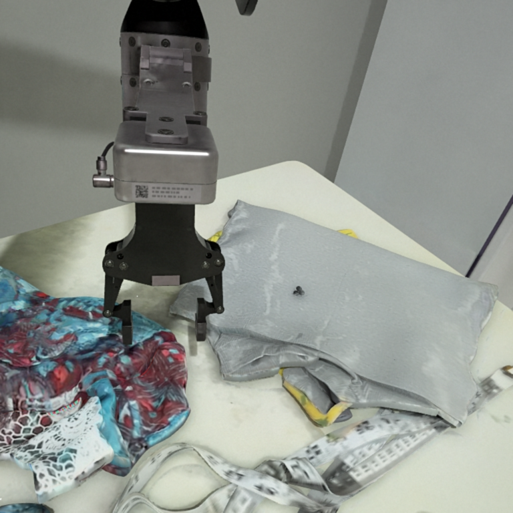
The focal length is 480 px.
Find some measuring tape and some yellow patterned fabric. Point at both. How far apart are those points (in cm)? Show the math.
Measuring tape: at (337, 485), depth: about 38.0 cm
Yellow patterned fabric: at (336, 411), depth: about 41.9 cm
Difference in the image plane: about 4.6 cm
Depth difference = 41.9 - 38.0 = 3.9 cm
Total distance = sqrt(difference in the image plane^2 + depth difference^2) = sqrt(4.6^2 + 3.9^2) = 6.0 cm
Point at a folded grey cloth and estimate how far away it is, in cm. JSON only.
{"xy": [384, 339], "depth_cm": 49.7}
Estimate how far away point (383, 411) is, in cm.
44.7
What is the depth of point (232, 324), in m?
0.48
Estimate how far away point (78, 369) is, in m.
0.41
